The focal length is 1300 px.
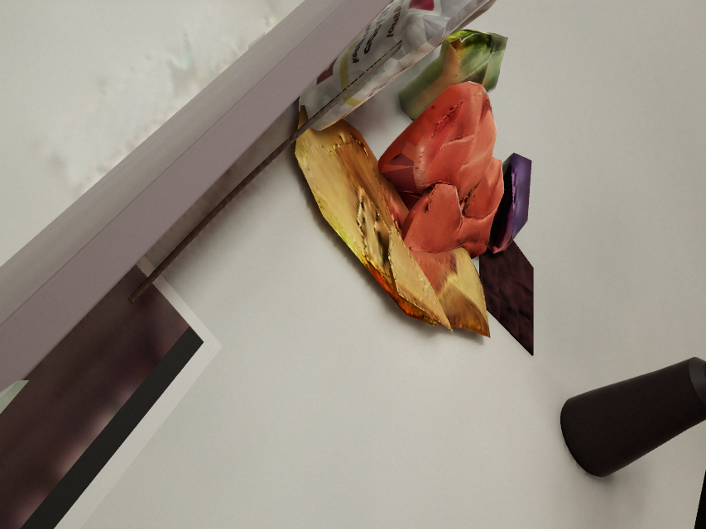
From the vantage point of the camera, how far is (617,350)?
1.512 m

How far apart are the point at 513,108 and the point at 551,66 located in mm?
175

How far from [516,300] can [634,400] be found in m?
0.172

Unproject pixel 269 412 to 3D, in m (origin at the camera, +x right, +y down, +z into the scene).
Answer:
(-0.066, 0.117, 1.030)

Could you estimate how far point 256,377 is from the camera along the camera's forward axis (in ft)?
3.405

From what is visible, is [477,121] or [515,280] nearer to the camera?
[477,121]

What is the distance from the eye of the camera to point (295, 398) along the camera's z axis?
1.060 meters

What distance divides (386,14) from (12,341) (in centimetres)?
86.5

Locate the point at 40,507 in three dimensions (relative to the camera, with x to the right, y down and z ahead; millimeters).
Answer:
(-200, 155, 833)

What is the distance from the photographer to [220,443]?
3.201 feet

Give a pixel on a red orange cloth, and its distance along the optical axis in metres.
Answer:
(447,172), 1.272 metres

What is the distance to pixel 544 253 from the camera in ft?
4.877

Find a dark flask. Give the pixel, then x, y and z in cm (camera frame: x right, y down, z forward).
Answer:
(666,401), at (30.9, 13.5, 127.5)

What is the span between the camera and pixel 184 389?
0.971 metres

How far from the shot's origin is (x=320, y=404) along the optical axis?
3.543ft

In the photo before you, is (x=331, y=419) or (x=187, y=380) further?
(x=331, y=419)

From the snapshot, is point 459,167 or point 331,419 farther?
point 459,167

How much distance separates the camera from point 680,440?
1527 millimetres

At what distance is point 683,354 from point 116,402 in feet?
3.045
